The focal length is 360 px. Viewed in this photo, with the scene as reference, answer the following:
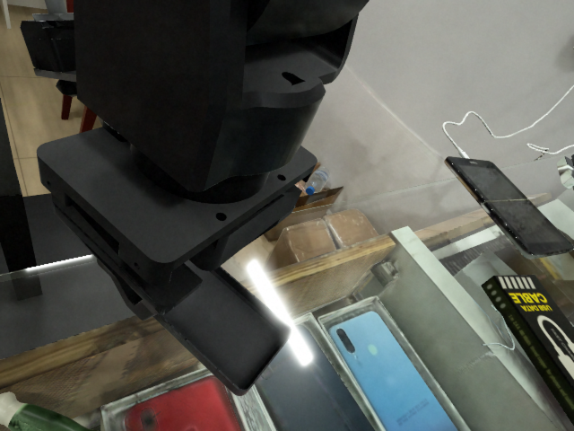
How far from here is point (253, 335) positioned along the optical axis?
0.210m

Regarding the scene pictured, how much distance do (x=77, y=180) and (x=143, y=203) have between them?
0.022 m

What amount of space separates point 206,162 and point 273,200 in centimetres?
6.3

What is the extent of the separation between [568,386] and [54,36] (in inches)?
17.19

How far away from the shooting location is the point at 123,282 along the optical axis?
182 millimetres

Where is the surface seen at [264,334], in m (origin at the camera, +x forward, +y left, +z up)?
(0.213, 0.013, -0.070)

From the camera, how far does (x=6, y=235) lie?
0.709m

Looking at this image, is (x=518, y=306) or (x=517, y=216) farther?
(x=517, y=216)

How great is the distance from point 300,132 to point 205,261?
0.204 ft

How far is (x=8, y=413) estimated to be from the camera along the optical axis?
0.176 m

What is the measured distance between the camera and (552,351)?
1.079 ft

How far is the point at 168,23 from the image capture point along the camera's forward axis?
83 millimetres

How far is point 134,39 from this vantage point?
0.301 ft

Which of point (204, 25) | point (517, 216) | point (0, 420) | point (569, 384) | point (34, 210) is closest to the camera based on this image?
point (204, 25)

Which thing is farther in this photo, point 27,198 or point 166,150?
point 27,198

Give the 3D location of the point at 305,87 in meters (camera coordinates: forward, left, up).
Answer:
(0.113, -0.006, 0.040)

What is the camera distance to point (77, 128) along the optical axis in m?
1.670
